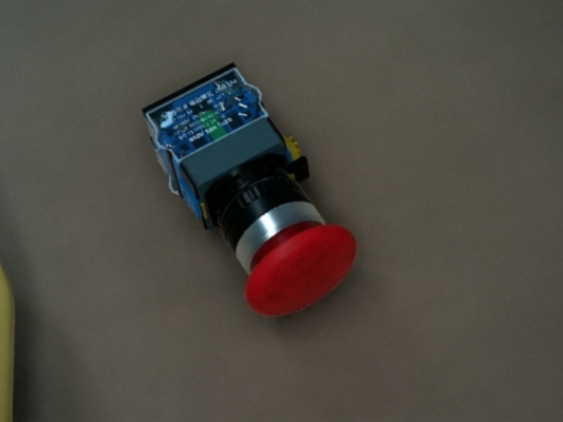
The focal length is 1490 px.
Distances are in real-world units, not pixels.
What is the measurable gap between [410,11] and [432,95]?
1.43 inches

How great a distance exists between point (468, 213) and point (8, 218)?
154 mm

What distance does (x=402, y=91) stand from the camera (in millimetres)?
517

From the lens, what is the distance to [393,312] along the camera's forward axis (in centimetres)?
47.8

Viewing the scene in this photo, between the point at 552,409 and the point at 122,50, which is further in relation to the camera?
the point at 122,50

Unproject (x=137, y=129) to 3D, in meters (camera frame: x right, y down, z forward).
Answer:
(-0.050, -0.028, 0.516)

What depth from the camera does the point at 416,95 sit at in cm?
51.6

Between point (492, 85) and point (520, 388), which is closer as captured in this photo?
point (520, 388)

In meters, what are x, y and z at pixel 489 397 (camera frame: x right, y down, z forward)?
(0.065, 0.058, 0.463)

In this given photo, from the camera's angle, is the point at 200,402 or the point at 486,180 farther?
the point at 486,180

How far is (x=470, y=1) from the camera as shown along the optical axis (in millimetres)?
533

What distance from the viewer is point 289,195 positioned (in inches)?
18.32

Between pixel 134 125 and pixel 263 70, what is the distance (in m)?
0.049

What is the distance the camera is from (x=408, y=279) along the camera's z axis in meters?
0.484

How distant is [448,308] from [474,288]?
0.037 feet

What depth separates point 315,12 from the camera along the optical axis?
0.535 metres

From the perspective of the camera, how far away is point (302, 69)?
524mm

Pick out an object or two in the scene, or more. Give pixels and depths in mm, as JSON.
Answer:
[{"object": "red button", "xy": [233, 179], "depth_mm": 472}]
